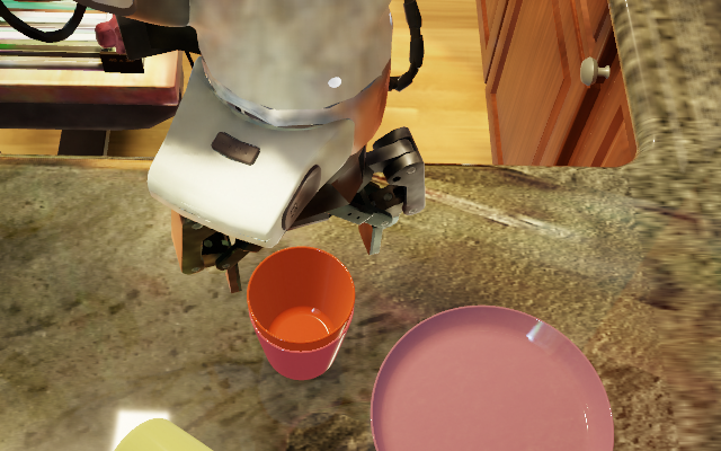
Prompt: I'd like to know the width of the orange cup @ <306, 280>.
Response: 0.077 metres

Prompt: Say how far the pinkish-red cup @ <284, 362> is from the orange cup @ <306, 280>.
Response: 0.066 metres

Prompt: Guess how far the pinkish-red cup @ <284, 362> is from the lens.
Response: 0.677 metres

